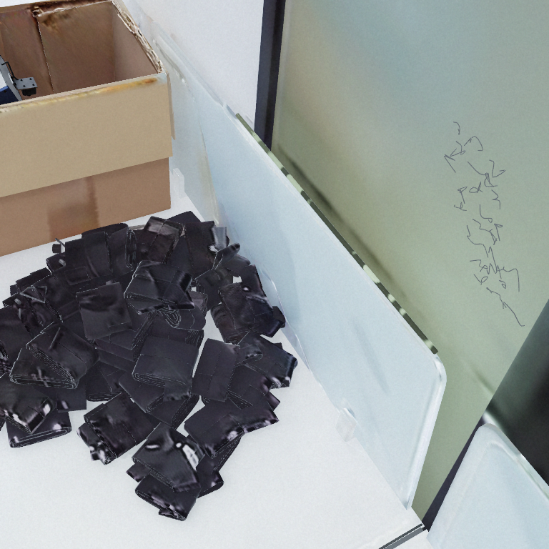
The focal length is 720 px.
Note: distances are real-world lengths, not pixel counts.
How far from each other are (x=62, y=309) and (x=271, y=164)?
1.230 feet

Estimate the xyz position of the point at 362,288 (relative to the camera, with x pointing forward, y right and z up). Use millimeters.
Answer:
(932, 114, -18)

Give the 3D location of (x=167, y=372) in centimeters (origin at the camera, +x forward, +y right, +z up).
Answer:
(103.0, -15.4, -14.0)

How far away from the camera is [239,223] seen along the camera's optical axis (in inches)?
48.69

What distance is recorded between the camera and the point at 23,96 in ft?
4.735

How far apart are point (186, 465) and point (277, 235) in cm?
36.9

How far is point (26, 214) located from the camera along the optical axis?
1268mm

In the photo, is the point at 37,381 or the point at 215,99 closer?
the point at 37,381

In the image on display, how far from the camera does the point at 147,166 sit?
4.329ft

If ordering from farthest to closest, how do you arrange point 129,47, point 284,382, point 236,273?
point 129,47
point 236,273
point 284,382

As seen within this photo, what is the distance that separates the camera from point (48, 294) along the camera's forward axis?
1.074 m

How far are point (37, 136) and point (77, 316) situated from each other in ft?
0.978

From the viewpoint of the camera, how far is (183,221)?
1321mm

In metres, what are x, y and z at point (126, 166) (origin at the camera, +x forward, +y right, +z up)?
(1.262, -0.261, 0.190)

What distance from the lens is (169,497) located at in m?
1.000

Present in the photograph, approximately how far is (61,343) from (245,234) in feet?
1.179

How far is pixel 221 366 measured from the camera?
3.557ft

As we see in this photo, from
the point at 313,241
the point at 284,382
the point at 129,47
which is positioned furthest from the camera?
the point at 129,47

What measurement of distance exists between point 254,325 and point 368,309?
10.99 inches

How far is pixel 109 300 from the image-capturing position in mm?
1034

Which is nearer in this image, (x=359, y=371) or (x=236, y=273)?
(x=359, y=371)

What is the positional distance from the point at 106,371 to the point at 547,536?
652 mm
